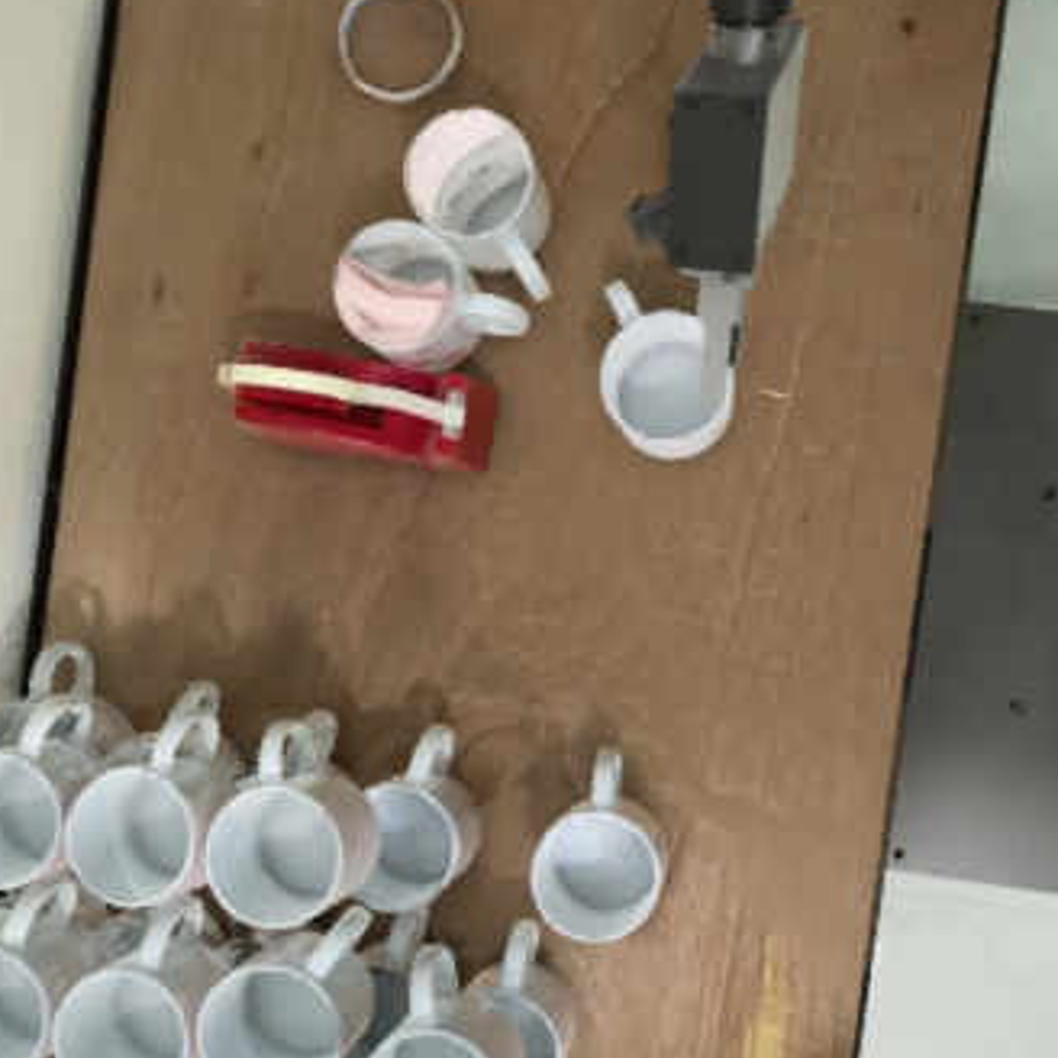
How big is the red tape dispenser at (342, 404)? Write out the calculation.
Real span ≈ 18.6 cm
Edge pixels: (216, 383), (493, 431)
Span in the image = √((493 - 216)² + (431 - 383)²) = 281 px
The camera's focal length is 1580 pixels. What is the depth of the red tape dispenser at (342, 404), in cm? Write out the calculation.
Distance from the camera = focal length × real span / span in the image = 1580 × 18.6 / 281 = 104.6 cm
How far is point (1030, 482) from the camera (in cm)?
137.1
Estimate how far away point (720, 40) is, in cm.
76.0
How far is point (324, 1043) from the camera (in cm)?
100.6
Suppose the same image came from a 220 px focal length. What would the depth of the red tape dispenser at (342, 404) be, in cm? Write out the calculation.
Distance from the camera = focal length × real span / span in the image = 220 × 18.6 / 281 = 14.6 cm
